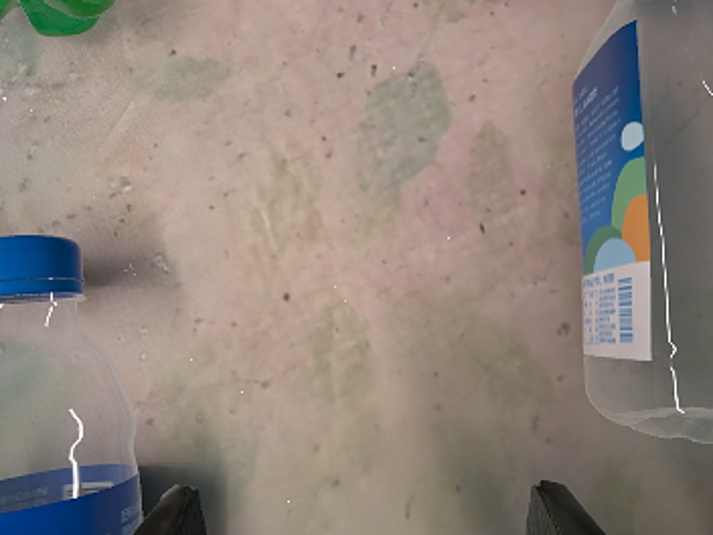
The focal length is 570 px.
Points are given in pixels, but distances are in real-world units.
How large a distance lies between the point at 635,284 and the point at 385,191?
84 mm

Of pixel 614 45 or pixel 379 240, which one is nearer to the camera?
pixel 614 45

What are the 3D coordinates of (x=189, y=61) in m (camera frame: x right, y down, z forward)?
(-0.061, -0.075, 0.200)

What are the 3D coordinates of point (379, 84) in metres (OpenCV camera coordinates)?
(0.008, -0.065, 0.198)

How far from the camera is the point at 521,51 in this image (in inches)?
7.80

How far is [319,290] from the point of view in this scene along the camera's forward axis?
19.1cm

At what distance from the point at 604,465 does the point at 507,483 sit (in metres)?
0.031

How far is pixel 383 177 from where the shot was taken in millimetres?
195

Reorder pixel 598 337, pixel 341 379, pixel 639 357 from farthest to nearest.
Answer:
pixel 341 379 → pixel 598 337 → pixel 639 357

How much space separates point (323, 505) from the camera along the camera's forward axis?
0.185 meters

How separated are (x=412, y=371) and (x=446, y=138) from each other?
0.080 m

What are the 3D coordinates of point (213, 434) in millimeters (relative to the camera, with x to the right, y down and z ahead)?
(-46, 54, 187)

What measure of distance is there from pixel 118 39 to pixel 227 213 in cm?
7.8

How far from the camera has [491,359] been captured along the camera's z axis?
188 mm

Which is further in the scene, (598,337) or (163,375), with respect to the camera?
(163,375)

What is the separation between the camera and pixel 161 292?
19.2cm

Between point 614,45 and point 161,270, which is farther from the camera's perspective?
point 161,270

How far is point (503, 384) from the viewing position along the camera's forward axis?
7.36 inches

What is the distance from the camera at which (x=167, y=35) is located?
0.661ft

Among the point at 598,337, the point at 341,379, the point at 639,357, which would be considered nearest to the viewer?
the point at 639,357

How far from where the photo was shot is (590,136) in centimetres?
17.0

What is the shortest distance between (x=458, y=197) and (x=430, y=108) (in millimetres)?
33

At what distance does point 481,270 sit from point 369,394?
0.180 ft
